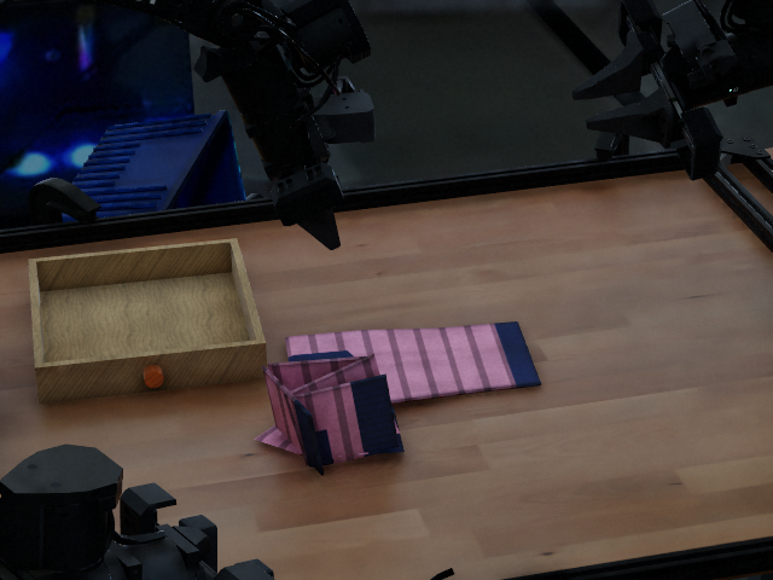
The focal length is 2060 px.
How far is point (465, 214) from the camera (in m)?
2.278
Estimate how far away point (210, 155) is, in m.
3.496
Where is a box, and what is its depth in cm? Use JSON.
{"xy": [195, 301], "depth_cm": 209.7}
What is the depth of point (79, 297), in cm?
211.1
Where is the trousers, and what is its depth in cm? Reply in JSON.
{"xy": [319, 388], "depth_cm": 178.9}
